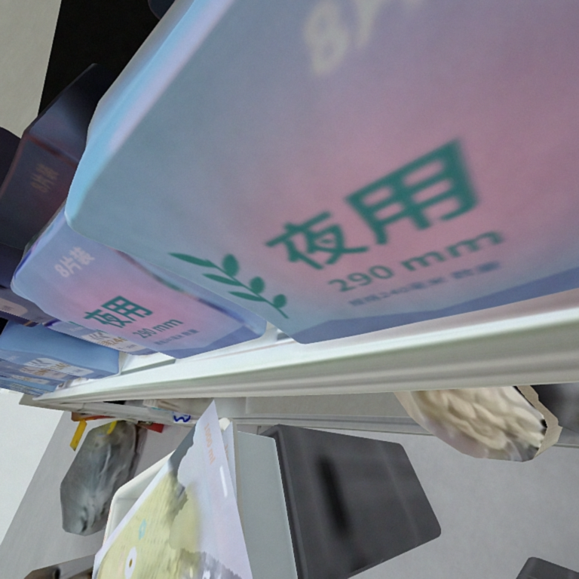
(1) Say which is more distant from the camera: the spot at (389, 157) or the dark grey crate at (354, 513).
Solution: dark grey crate at (354, 513)
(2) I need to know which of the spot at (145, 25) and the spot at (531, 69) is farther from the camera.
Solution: spot at (145, 25)
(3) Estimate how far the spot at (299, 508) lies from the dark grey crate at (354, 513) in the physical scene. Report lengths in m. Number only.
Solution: 0.12
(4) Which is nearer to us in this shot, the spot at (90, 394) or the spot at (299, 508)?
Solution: spot at (299, 508)
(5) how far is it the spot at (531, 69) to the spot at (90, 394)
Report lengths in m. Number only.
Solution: 0.55
